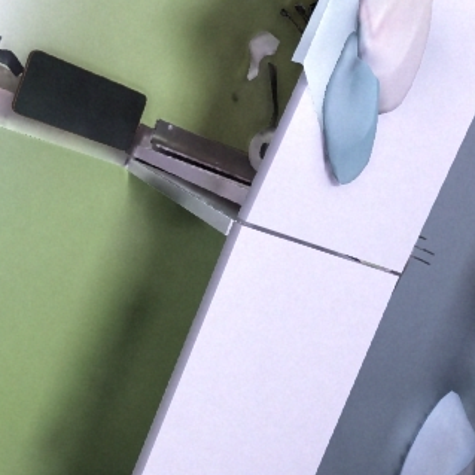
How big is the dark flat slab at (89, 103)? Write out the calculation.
Physical span ≈ 16.3 cm
Opposite edges: (19, 79), (139, 121)
Apparent span = √((139 − 19)² + (121 − 79)²) = 127 px
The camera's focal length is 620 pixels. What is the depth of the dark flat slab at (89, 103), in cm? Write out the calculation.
Distance from the camera = focal length × physical span ÷ apparent span = 620 × 16.3 ÷ 127 = 79.6 cm
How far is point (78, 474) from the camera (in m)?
1.018
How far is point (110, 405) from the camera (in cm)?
101.6
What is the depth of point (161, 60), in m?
0.898
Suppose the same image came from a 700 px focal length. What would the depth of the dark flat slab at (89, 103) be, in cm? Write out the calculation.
Distance from the camera = focal length × physical span ÷ apparent span = 700 × 16.3 ÷ 127 = 89.8 cm
